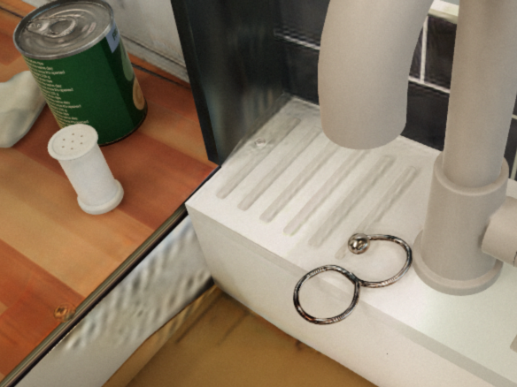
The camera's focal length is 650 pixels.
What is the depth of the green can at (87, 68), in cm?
42.4
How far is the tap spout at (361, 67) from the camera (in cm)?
18.4
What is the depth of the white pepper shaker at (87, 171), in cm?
40.1
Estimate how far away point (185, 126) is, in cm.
45.5
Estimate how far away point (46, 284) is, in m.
0.385
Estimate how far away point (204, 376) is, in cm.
44.7
